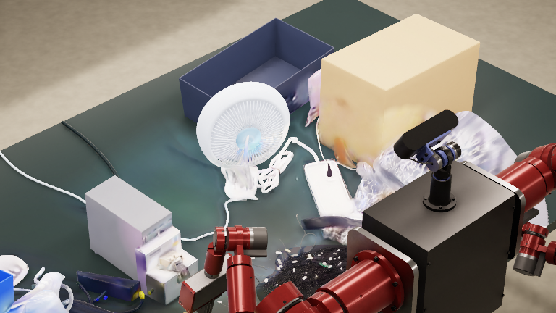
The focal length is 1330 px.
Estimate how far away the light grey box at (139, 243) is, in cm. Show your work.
Physical span ≈ 27.5 cm
Edges: (134, 299), (145, 195)
Span in the image = √((145 - 134)² + (299 - 195)²) = 105 px
Depth = focal length × physical span / span in the image = 1330 × 27.5 / 105 = 348.3 cm
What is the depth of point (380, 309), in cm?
272.3
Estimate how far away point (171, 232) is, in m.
3.422
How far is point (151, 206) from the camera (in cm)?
343.4
